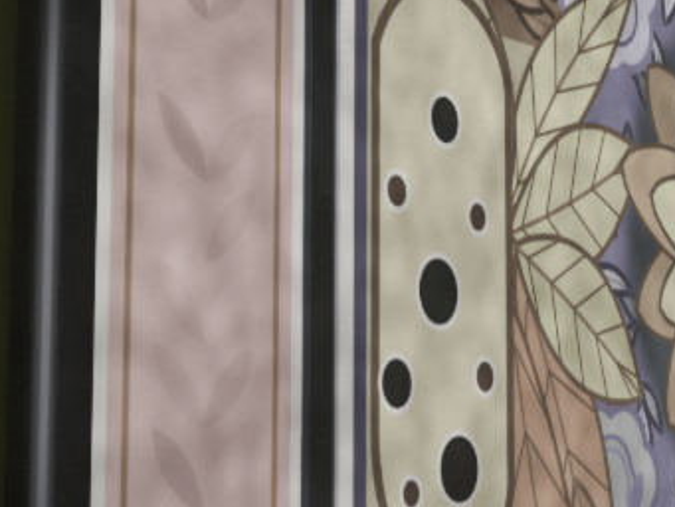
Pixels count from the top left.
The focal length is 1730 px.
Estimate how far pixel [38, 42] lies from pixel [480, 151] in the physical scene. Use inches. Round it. Straight line: 2 in.
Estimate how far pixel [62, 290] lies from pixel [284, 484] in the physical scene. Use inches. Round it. Straight line: 1 in.
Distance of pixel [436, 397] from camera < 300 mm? Yes
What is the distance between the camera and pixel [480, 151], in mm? That's 157 mm.
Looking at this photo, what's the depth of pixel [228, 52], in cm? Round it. I'd say 13 cm.
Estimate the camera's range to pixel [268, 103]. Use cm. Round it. Somewhere near 13 cm.
